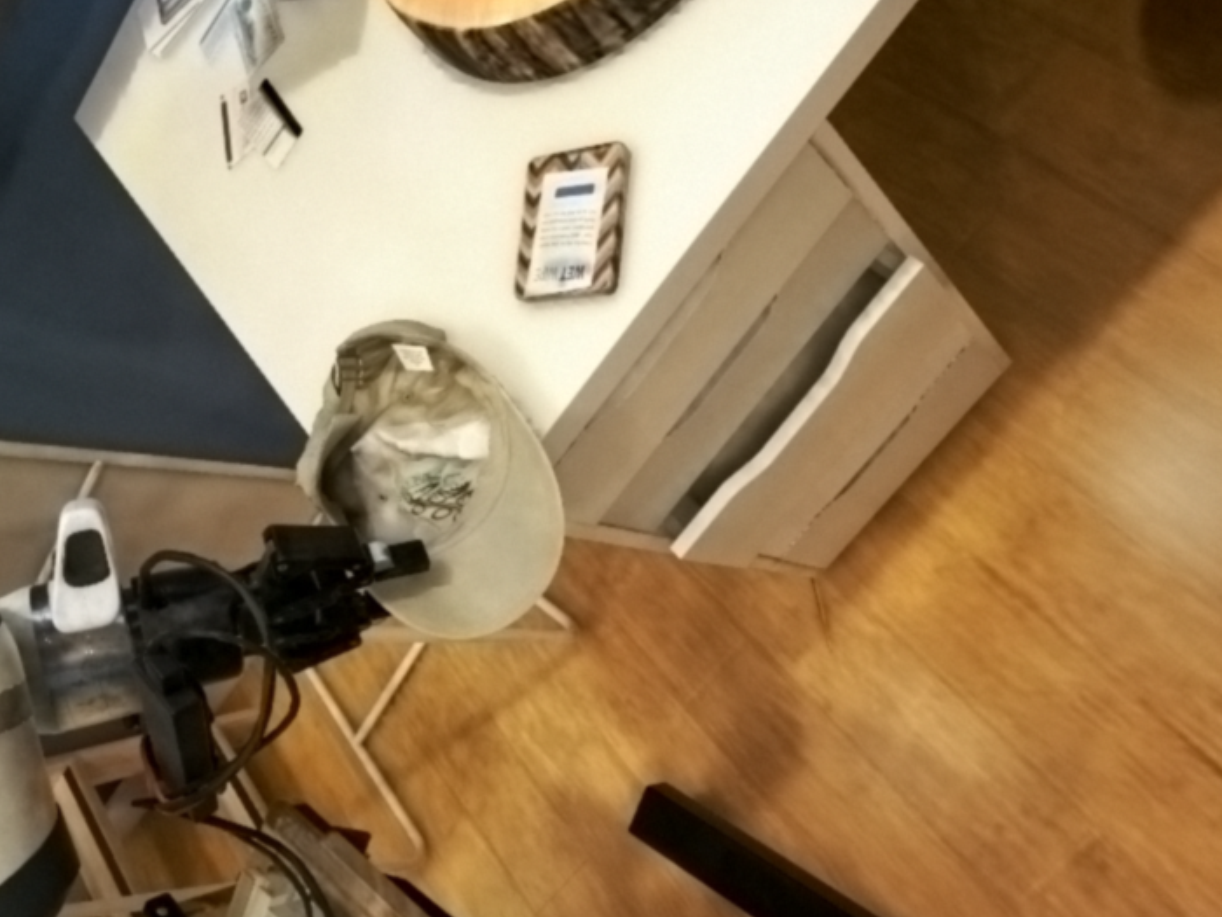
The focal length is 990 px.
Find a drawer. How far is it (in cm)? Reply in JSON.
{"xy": [810, 303], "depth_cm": 81.5}
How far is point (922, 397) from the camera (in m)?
1.109
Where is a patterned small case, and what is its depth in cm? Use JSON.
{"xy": [611, 219], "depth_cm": 65.6}
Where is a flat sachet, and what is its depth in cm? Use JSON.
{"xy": [564, 210], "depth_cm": 67.5}
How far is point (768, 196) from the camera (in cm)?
67.3
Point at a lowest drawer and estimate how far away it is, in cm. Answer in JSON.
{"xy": [858, 495], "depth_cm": 119.5}
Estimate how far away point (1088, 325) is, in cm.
118.6
